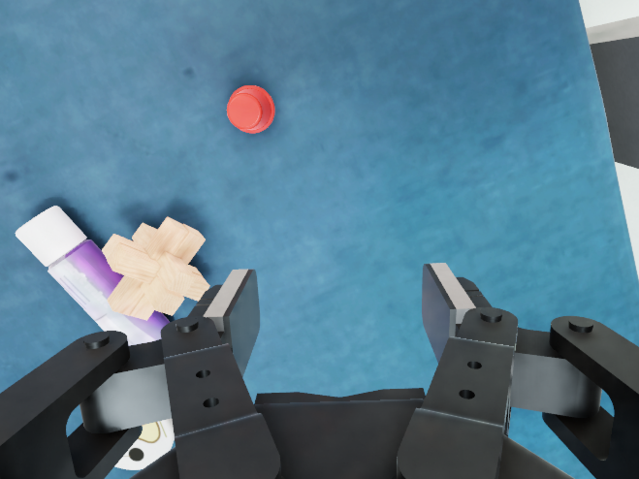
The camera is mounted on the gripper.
From the camera's viewpoint, the farther of pixel 495,369 and pixel 109,178 is pixel 109,178.
From the camera's viewpoint, the farther of the light wooden cross-shaped puzzle at 170,255 and pixel 84,369 is the light wooden cross-shaped puzzle at 170,255.
From the camera's viewpoint, the farther of pixel 610,215 and pixel 386,450 is pixel 610,215.
The distance from pixel 84,369 to the small red cup at 242,107 is 236 millimetres.
distance from pixel 389,109 to the light wooden cross-shaped puzzle at 170,255 is roughly 177 millimetres
The camera is separated from the small red cup at 242,107 by 308 millimetres.
